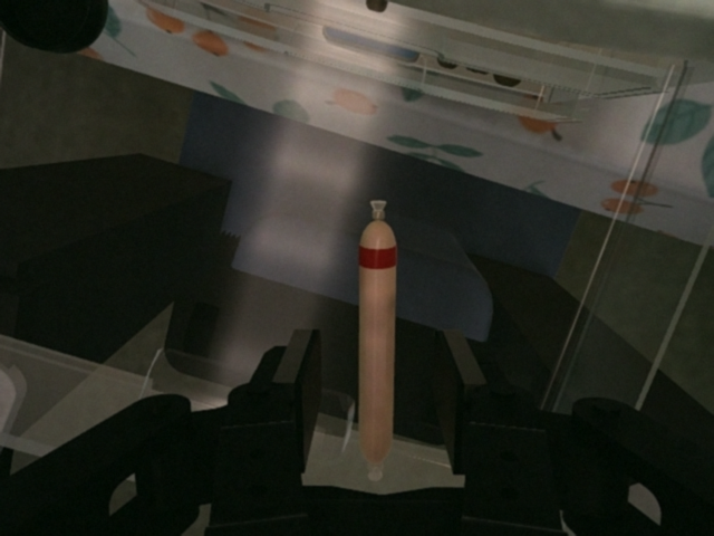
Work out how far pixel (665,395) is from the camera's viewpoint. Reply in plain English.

It's about 457mm away.

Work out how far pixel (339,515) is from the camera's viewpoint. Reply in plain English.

It's about 80mm away.

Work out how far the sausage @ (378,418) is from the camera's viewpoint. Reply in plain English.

It's about 174mm away.

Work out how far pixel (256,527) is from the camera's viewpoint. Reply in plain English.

It's about 65mm away.

